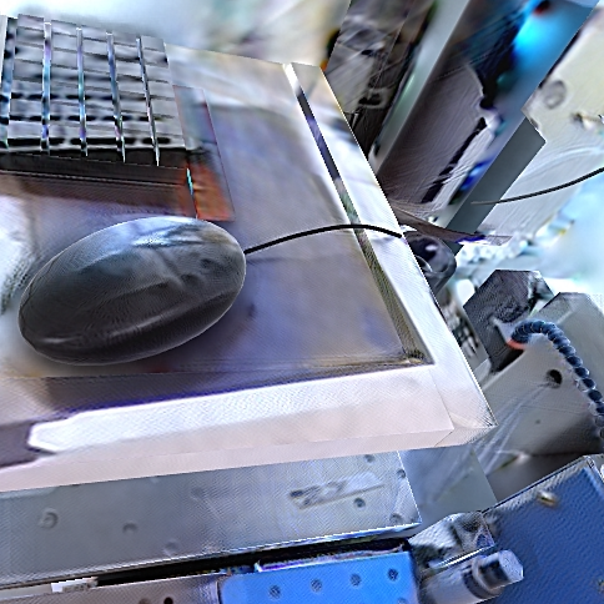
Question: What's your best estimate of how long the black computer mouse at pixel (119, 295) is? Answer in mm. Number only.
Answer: 103

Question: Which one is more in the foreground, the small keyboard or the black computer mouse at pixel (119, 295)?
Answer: black computer mouse

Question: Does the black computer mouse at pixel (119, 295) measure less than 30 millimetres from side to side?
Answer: Nope.

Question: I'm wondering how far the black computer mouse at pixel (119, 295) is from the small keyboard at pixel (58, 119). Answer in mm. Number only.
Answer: 130

